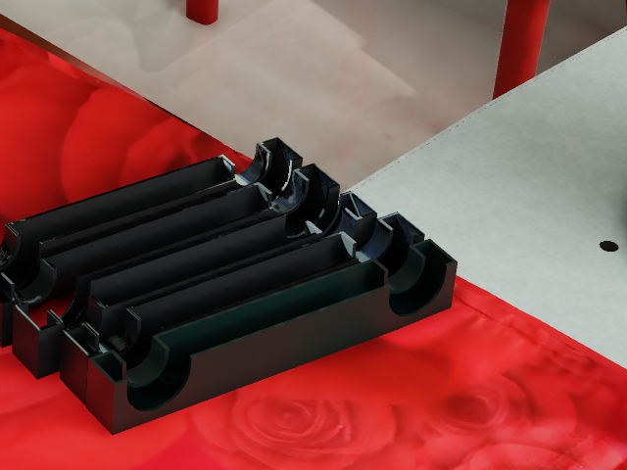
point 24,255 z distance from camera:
1.28 m
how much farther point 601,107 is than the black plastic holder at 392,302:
0.53 m
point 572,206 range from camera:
1.71 m
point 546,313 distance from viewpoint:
1.61 m
